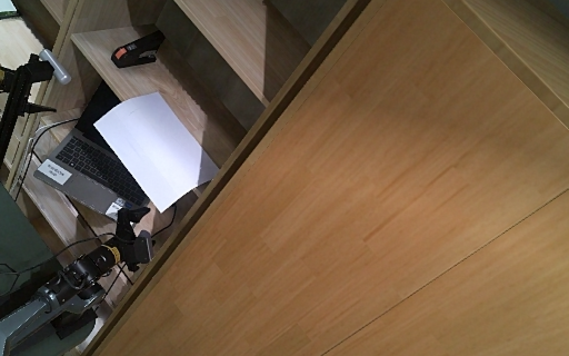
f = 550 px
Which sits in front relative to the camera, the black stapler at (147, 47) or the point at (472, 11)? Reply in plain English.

The nearer one is the point at (472, 11).

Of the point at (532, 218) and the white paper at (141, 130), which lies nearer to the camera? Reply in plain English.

The point at (532, 218), by the look of it.

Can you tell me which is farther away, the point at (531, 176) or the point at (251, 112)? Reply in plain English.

The more distant is the point at (251, 112).

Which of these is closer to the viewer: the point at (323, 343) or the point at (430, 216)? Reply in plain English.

The point at (430, 216) is in front.

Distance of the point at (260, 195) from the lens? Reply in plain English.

The point at (260, 195) sits about 111.3cm away.

